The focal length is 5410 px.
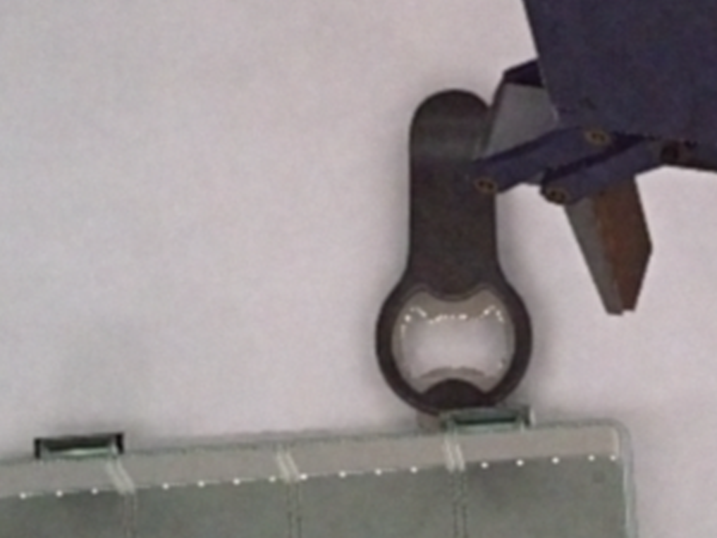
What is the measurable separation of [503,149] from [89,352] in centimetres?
28.5

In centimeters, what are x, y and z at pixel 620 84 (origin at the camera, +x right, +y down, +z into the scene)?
(6.1, -4.3, 125.5)

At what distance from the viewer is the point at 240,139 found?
62.32 inches

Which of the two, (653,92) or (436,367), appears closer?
(653,92)

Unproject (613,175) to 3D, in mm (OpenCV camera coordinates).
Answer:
(61, -22, 1299)

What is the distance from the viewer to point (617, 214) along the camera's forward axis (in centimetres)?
133.4

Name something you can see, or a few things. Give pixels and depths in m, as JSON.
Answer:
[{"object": "black bottle opener", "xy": [438, 159], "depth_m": 1.563}]

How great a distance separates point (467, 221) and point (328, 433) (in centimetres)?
7.3

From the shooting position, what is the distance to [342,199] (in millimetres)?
1577

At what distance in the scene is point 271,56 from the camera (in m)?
1.588

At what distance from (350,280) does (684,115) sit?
32.5cm

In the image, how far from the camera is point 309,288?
157.2 cm

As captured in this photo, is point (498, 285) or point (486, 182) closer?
point (486, 182)

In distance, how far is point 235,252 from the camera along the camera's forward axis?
157.6 cm

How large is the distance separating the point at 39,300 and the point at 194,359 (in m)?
0.049

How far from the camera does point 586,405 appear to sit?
1.558 metres

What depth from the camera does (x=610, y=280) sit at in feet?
4.431
